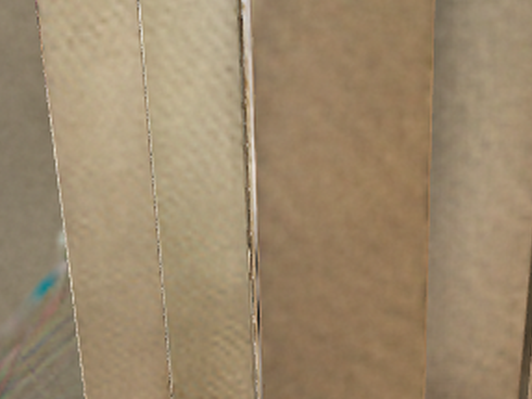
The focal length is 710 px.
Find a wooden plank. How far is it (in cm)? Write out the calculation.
Location: (340, 104)
Opposite edges: (254, 223), (429, 223)
Apparent size = 429 - 254 = 175 px
Actual size ~ 2.9 cm
Depth = focal length * actual size / apparent size = 710 * 2.9 / 175 = 11.8 cm
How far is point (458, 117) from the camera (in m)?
0.138
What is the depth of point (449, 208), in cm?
14.3
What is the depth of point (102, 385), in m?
0.239
